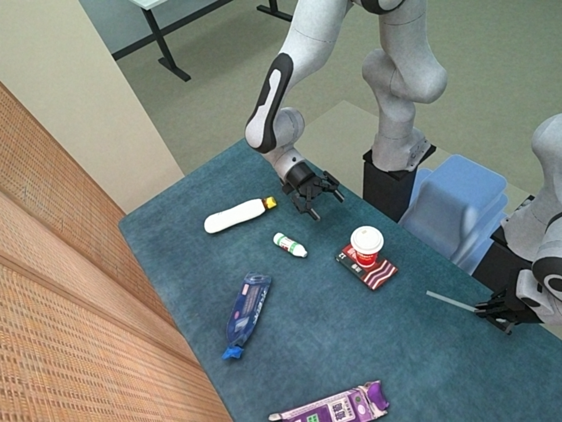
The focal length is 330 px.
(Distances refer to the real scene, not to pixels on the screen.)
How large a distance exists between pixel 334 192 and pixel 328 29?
16.63 inches

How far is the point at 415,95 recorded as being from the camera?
2.930 ft

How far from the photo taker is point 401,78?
881 mm

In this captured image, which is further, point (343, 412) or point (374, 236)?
point (374, 236)

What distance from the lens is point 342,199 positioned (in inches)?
36.81

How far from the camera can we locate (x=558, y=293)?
60.0 cm

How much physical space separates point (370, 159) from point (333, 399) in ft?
2.635

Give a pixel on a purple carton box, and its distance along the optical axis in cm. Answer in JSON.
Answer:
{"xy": [358, 406], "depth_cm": 76.0}

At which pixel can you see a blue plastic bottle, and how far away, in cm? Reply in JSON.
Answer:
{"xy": [257, 294], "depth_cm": 93.5}

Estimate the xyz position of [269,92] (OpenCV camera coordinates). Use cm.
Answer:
(-2.8, -28.3, 77.8)

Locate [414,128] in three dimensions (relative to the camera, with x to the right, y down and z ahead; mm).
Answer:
(474, -292, 1157)

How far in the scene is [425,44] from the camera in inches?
32.50

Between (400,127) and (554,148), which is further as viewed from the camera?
(400,127)

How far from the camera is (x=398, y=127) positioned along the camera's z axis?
102.8 cm

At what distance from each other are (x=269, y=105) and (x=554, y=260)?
0.656m

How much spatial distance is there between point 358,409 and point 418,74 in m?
0.840

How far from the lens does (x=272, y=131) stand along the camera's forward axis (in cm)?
83.1

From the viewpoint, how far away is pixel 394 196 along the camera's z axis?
125.0cm

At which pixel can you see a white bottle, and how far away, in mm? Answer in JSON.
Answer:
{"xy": [248, 208], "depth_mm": 1128}

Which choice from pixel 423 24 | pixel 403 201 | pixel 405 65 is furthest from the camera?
pixel 403 201
